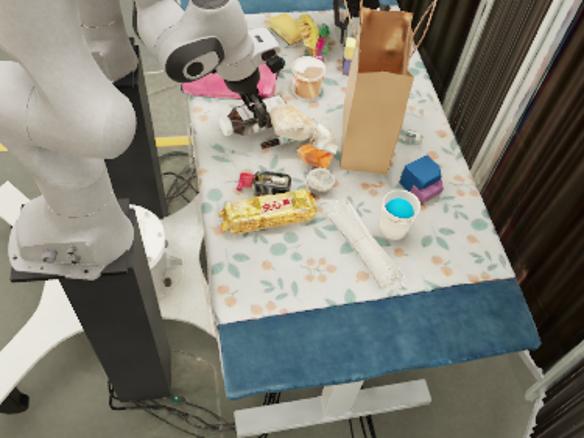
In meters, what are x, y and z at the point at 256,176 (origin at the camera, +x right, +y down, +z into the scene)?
(-0.073, -0.086, 1.251)

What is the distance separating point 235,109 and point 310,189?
25.2 centimetres

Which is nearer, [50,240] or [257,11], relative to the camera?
[50,240]

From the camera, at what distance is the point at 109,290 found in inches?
47.33

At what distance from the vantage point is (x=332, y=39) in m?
1.573

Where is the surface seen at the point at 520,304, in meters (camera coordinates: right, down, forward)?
(0.442, 0.165, 1.146)

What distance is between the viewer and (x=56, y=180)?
0.955 meters

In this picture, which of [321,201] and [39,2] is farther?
[321,201]

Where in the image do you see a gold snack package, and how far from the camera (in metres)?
(288, 211), 1.189 metres

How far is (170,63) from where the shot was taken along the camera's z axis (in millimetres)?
1073

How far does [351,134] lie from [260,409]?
2.837 ft

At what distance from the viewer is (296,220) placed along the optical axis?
1.214 meters

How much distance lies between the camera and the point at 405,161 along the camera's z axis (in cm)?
134.3

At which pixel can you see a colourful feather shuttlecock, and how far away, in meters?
[309, 25], 1.540 meters

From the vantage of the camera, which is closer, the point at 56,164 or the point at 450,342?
the point at 56,164

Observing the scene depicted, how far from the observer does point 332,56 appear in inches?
60.38

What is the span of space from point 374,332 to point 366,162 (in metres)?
0.386

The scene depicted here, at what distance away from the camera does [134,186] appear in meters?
1.725

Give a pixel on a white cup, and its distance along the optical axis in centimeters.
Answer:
[390, 229], 118.5 centimeters

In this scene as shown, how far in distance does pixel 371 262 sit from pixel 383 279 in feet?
0.137

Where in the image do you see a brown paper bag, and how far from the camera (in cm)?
(380, 38), 128.1 cm
